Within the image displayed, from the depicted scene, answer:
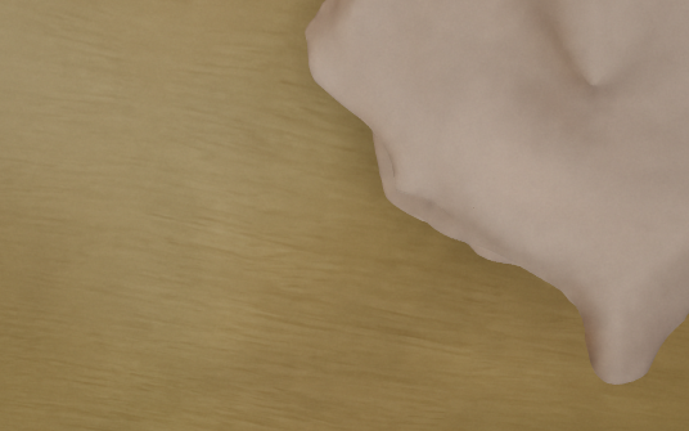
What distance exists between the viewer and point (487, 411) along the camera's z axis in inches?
14.92

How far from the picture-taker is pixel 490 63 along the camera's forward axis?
0.595ft

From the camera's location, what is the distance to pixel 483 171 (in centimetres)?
20.5

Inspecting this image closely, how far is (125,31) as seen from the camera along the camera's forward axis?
258mm

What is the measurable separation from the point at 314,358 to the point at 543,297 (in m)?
0.103

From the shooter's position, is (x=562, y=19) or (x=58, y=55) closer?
(x=562, y=19)

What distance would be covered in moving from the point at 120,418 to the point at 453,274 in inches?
6.80

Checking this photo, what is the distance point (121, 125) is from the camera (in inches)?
10.90

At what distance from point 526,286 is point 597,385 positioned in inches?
3.02

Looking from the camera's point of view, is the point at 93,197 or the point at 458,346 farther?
the point at 458,346

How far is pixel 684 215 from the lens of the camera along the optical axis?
196mm

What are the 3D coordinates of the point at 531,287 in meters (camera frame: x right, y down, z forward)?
(0.078, 0.031, 0.335)

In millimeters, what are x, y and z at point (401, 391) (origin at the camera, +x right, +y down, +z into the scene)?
(27, 83, 367)

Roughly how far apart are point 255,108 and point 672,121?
5.76 inches

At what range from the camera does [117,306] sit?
1.064ft

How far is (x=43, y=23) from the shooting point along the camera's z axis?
254mm

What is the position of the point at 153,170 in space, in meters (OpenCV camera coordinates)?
(-0.070, -0.016, 0.288)

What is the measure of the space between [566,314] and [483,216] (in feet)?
0.501

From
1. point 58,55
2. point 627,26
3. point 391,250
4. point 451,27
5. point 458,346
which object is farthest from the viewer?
point 458,346

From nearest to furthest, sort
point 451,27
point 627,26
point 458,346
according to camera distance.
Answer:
point 627,26, point 451,27, point 458,346

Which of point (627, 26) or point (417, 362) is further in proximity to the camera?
point (417, 362)

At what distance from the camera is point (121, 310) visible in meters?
0.326

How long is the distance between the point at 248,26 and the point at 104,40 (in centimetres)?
4.7
